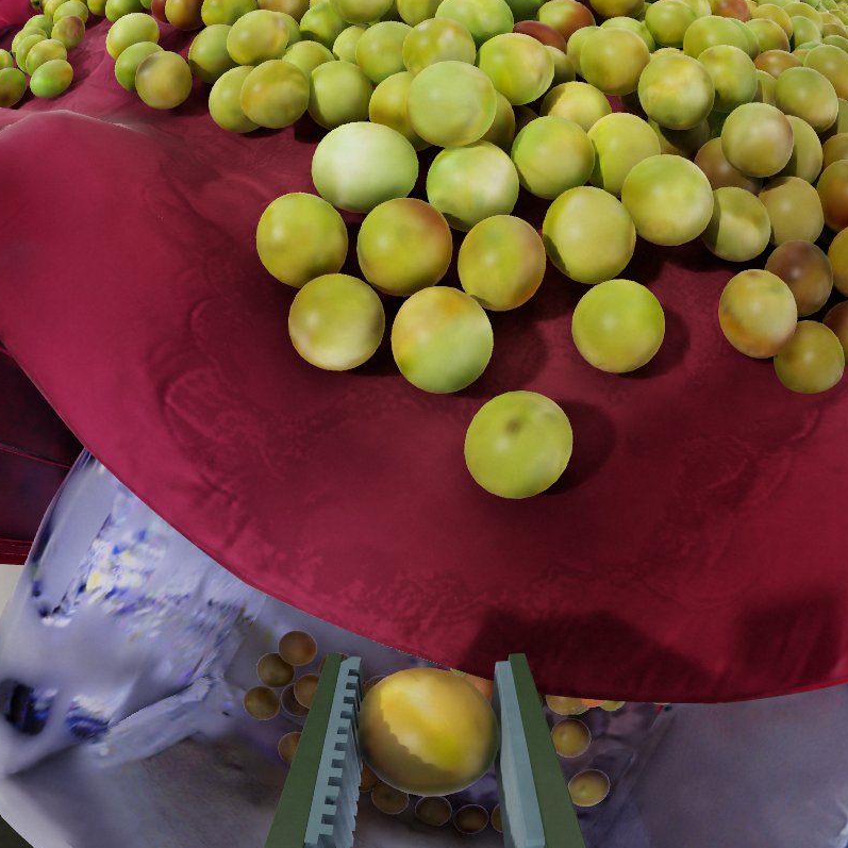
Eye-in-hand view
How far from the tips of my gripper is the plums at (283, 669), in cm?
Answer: 32.9cm
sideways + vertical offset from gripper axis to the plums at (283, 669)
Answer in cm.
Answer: left 12.0cm, down 22.3cm
